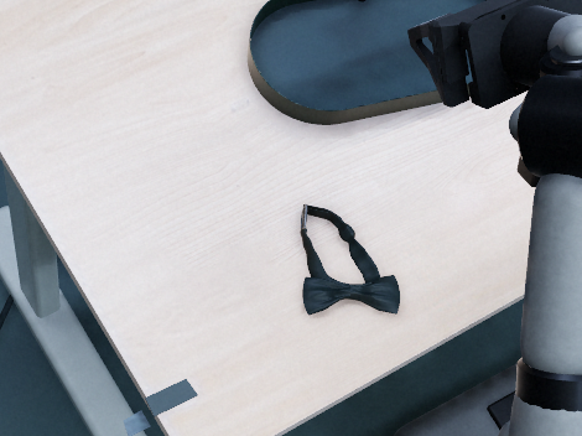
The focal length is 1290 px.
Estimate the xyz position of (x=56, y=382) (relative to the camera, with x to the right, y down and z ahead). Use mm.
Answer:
(-326, 230, 1849)

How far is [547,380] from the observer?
787 millimetres

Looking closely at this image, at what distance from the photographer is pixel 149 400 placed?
119.6cm

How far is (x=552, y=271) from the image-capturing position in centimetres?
77.9

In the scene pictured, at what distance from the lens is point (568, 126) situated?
75.5 centimetres

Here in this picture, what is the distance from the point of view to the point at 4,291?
1.90 m

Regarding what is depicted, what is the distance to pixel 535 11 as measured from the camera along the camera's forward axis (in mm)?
903

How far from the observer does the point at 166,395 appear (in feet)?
3.94

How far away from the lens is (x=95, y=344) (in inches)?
74.04

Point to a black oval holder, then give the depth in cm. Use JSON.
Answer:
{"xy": [357, 72], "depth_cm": 138.5}
